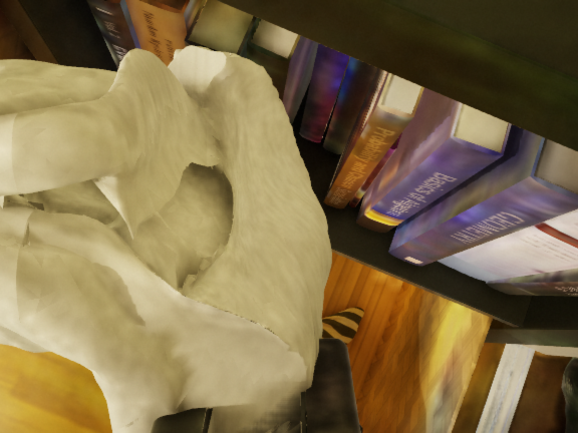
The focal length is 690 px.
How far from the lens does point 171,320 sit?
77mm

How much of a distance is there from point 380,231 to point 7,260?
46.7 centimetres

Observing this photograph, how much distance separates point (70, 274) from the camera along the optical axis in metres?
0.073

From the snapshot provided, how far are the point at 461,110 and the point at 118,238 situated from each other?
0.830 ft

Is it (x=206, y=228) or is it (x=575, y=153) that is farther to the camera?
(x=575, y=153)

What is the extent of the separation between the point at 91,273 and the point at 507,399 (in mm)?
1685

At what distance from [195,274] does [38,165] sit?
0.027 metres

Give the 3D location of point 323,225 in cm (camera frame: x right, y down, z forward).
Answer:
(0.5, 0.1, 10.7)

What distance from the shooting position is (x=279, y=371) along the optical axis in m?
0.083

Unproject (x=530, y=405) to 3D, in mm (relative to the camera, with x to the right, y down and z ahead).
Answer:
(566, 443, 1622)

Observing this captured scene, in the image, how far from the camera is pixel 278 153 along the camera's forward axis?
0.112 meters

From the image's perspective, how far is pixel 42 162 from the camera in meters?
0.072

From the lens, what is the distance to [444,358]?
2.053 ft

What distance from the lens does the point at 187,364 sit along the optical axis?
8.0 centimetres

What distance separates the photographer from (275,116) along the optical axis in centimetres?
11.4

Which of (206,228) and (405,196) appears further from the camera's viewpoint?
(405,196)

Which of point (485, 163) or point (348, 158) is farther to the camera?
point (348, 158)

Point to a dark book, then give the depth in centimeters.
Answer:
[349, 97], 41.9 centimeters
